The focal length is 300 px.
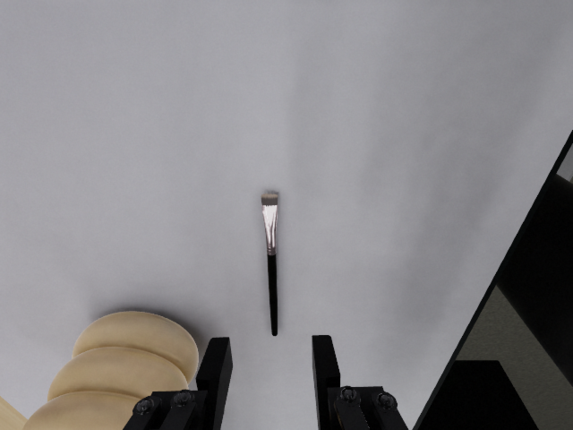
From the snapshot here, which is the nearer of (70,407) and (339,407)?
(339,407)

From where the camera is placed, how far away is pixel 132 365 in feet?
0.715

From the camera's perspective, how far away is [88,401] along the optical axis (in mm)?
195

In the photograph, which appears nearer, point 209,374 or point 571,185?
point 209,374

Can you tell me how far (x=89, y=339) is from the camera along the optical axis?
23.7 cm

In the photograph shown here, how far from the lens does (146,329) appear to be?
0.242 metres

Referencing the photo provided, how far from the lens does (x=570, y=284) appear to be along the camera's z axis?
0.249 m

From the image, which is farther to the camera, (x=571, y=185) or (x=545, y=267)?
(x=571, y=185)

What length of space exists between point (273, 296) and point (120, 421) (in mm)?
125

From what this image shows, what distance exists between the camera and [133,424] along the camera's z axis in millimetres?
83

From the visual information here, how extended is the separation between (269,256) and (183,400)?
13.1 cm

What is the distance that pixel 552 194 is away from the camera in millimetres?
309

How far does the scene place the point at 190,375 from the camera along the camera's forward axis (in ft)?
0.870

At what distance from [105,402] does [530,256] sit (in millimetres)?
368

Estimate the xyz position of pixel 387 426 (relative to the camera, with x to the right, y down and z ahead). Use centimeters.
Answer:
(2.7, 5.6, 8.0)

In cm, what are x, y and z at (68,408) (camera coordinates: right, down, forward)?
(-13.8, 12.2, 19.1)
